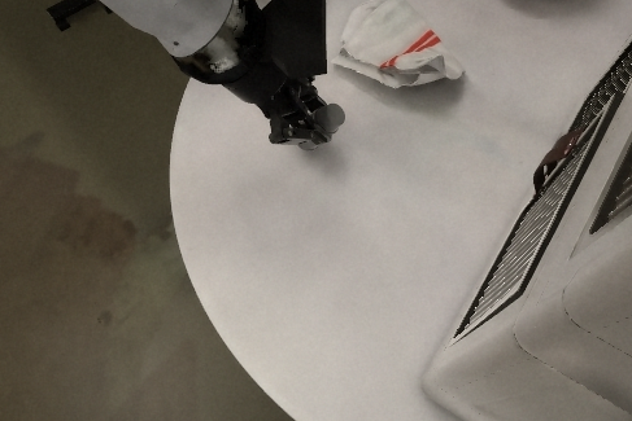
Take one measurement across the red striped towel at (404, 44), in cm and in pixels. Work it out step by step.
Actual span ≈ 19.1 cm
Edges: (346, 22), (464, 68)
Span in pixels = √((464 − 346)² + (68 − 22)²) = 127 px
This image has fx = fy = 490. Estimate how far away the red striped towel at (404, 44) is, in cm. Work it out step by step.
Distance = focal length × actual span ÷ span in pixels = 490 × 19.1 ÷ 127 = 73.7 cm
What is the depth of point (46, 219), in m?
1.454
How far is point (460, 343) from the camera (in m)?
0.438
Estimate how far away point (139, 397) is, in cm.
124.6
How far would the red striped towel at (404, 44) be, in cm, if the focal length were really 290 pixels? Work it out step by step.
Distance = focal length × actual span ÷ span in pixels = 290 × 19.1 ÷ 127 = 43.6 cm
